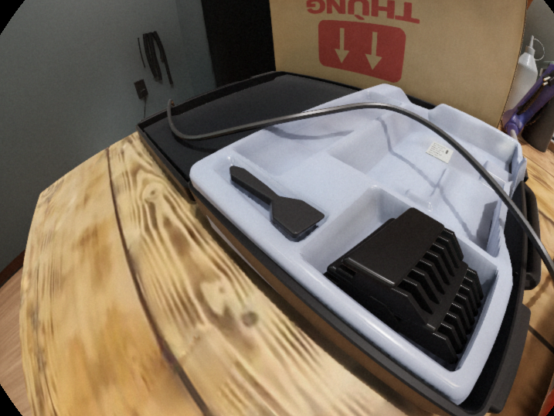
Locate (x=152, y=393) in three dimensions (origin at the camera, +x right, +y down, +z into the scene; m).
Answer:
(-0.069, 0.100, 0.083)

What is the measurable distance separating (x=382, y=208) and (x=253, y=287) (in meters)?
0.088

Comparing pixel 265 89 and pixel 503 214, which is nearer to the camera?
pixel 503 214

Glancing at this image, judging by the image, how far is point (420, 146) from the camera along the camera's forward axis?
0.197 m

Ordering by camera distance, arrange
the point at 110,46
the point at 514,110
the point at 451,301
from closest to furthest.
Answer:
the point at 451,301
the point at 514,110
the point at 110,46

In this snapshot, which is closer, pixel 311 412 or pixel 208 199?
pixel 311 412

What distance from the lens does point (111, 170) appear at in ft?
0.810

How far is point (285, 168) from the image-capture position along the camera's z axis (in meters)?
0.150

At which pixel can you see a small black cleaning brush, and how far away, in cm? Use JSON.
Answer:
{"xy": [298, 220], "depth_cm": 10.3}

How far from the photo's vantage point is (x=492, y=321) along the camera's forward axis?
62 millimetres

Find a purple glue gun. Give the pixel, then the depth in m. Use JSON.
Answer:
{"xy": [510, 121], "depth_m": 0.243}

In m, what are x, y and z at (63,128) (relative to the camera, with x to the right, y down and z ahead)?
(-1.318, -0.487, 0.923)

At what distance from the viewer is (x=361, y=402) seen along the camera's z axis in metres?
0.077

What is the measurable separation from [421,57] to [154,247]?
0.372 meters

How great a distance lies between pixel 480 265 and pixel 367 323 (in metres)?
0.076

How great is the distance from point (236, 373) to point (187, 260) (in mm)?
81

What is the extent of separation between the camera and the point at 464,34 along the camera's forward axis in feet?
0.499

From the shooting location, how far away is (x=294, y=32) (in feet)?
1.118

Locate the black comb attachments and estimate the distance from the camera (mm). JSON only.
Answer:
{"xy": [392, 260], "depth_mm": 82}

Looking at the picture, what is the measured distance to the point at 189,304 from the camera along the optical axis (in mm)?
123
